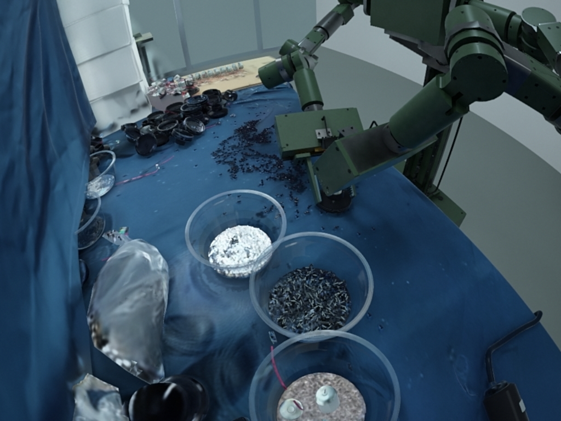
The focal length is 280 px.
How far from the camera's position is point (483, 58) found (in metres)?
0.148

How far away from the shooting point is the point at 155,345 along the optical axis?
0.962 feet

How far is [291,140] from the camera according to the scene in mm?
459

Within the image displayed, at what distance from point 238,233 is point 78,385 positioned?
0.321 m

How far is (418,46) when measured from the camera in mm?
618

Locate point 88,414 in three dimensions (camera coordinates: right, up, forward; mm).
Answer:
(-205, -218, 189)

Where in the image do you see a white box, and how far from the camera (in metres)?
(92, 37), 0.555 metres

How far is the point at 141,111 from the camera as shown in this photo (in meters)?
0.795

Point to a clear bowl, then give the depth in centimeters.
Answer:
[341, 354], 26.0 centimeters

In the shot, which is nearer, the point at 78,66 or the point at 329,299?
the point at 329,299

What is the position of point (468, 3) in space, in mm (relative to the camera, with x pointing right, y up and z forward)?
(452, 498, 426)

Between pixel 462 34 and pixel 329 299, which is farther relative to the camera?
pixel 329 299

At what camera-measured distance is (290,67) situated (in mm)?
502

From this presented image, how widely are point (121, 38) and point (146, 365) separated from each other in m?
0.827

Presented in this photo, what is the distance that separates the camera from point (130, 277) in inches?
12.50

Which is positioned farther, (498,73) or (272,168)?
(272,168)

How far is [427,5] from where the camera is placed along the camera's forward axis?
502mm

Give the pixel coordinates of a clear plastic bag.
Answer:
(115, 292)

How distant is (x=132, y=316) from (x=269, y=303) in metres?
0.175

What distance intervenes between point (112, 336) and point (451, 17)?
505 mm
